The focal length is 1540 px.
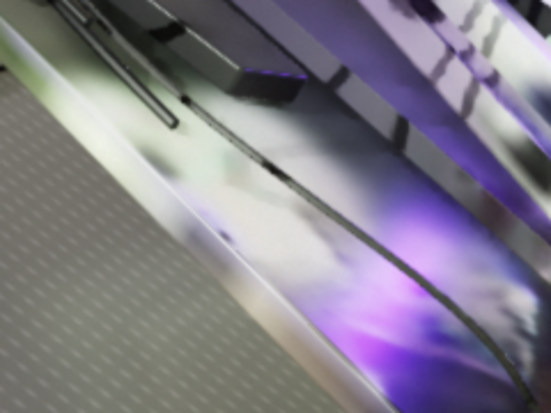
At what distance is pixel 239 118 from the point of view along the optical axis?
60.5 centimetres

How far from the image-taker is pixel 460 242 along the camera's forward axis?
616 millimetres

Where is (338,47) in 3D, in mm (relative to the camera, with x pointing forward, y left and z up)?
(678, -28, 70)

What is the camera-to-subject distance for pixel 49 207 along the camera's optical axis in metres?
1.89

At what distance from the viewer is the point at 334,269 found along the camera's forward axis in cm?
54.8

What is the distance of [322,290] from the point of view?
533mm

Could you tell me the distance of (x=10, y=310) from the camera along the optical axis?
1690mm

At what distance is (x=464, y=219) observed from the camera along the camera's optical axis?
25.01 inches

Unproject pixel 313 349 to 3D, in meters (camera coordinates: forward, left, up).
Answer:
(0.512, -0.012, -0.048)

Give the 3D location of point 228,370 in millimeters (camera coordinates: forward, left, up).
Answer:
(1812, 56, -193)

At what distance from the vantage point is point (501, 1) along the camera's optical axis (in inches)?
26.90

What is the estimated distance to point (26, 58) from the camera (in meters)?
0.57
